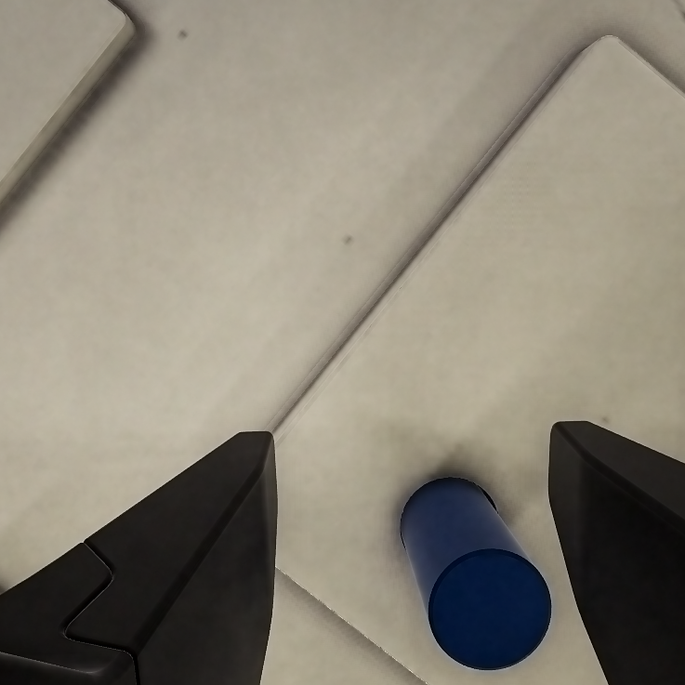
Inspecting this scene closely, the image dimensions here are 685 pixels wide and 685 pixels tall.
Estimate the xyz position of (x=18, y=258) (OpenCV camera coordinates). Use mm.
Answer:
(-58, -15, 160)

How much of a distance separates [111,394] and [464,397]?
0.209 ft

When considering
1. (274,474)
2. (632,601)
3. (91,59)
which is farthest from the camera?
(91,59)

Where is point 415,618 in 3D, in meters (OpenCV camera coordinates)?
(0.013, 0.047, 0.155)

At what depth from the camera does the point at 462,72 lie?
0.16m

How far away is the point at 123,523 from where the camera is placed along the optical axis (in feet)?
0.25

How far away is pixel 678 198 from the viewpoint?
14.9 centimetres

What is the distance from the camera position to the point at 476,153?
161mm

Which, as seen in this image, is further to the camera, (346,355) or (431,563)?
(346,355)

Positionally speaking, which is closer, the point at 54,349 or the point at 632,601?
the point at 632,601

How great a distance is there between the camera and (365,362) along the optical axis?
15.0cm

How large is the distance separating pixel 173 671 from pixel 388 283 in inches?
4.19

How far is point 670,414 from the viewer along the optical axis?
6.02 inches

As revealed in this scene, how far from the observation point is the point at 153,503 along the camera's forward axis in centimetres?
8.1

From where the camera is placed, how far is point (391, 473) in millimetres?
152

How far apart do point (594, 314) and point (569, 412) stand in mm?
17

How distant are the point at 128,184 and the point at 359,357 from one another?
5.2 centimetres
